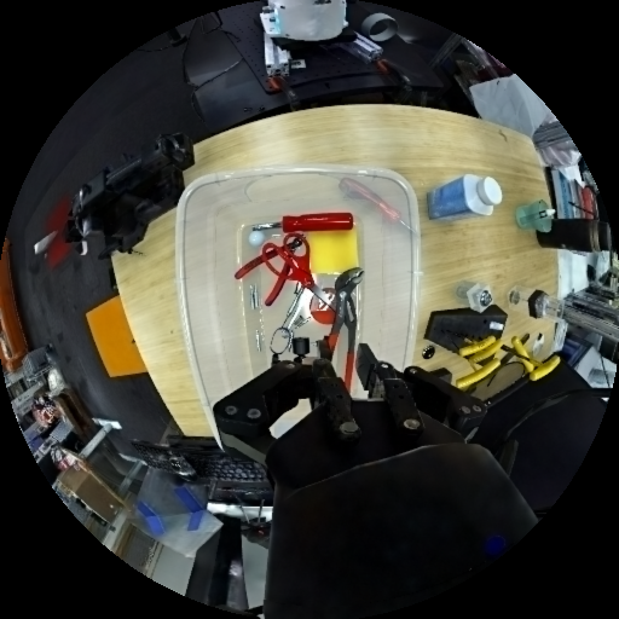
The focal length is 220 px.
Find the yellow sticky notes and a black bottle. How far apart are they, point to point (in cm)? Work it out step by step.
Yellow sticky notes: at (330, 259), depth ≈ 33.1 cm
Black bottle: at (541, 238), depth ≈ 31.1 cm
Gap in the image plane ≈ 59.6 cm
Depth gap = 33.1 - 31.1 = 2.0 cm
Straight-line distance = √(gap in the image plane² + depth gap²) = √(59.6² + 2.0²) = 59.6 cm
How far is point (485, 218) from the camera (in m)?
0.32
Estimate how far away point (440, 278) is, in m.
0.35
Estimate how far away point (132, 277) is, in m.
0.34
